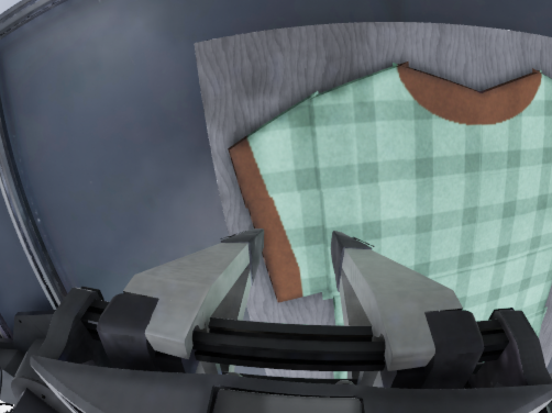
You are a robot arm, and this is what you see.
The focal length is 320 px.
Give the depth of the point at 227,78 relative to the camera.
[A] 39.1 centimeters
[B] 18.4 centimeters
B
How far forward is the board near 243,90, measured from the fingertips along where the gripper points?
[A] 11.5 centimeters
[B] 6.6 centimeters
B
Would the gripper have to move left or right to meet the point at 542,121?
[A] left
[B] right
B
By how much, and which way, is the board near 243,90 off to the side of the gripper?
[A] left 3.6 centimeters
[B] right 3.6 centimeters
A
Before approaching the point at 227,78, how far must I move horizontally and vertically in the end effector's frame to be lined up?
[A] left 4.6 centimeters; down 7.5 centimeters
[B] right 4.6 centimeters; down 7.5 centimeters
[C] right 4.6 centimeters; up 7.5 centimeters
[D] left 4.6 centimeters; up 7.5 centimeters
D
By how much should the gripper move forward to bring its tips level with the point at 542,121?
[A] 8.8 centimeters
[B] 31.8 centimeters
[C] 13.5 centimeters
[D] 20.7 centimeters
A
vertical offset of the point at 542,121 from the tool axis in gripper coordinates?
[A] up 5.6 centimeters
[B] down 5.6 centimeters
A
